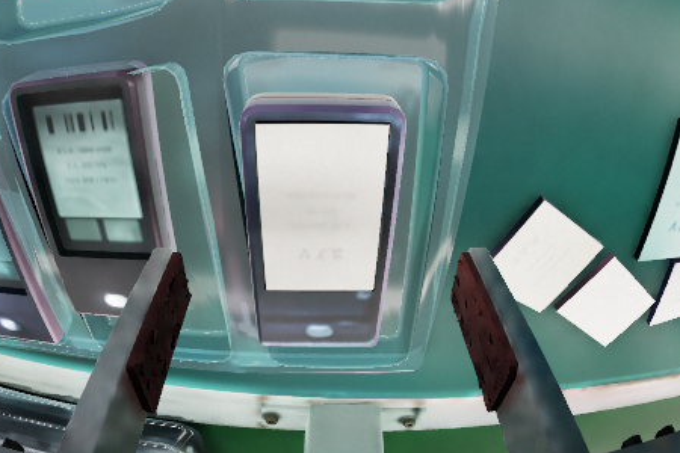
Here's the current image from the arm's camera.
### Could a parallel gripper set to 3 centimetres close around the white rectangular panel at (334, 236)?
no

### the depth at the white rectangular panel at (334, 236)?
15.5 centimetres

